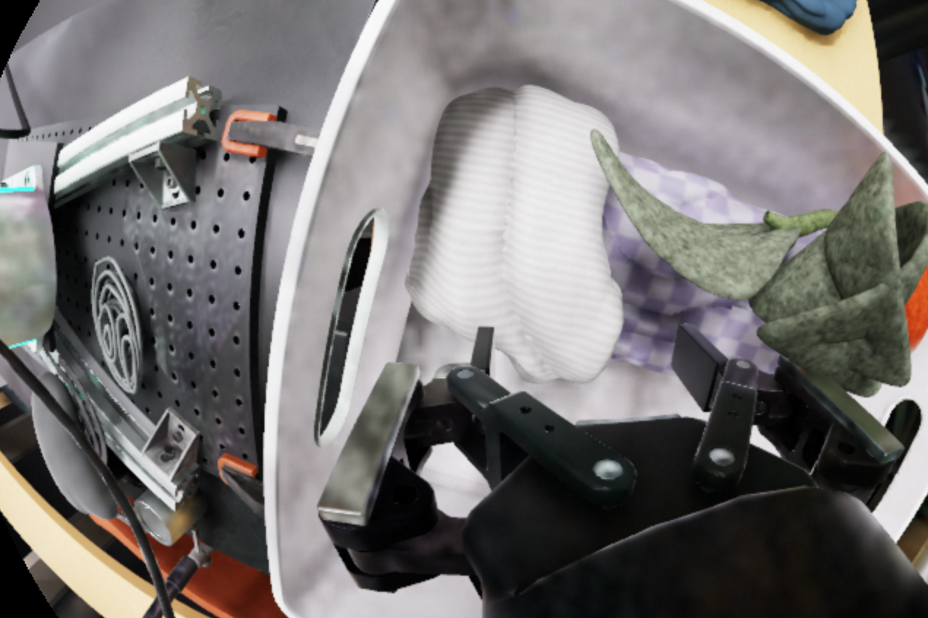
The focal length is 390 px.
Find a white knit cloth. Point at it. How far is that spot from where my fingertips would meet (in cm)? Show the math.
Where the fingertips would meet: at (584, 337), depth ≈ 17.2 cm
White knit cloth: at (522, 162), depth ≈ 16.6 cm
Ahead = object depth - fingertip depth = 16.6 - 17.2 = -0.6 cm
Right of the fingertips ≈ -2.8 cm
Down from the fingertips ≈ -7.8 cm
Straight-line distance = √(ahead² + right² + down²) = √((-0.6)² + (-2.8)² + (-7.8)²) = 8.3 cm
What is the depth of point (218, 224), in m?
0.211
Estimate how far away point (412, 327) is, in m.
0.255
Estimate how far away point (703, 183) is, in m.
0.187
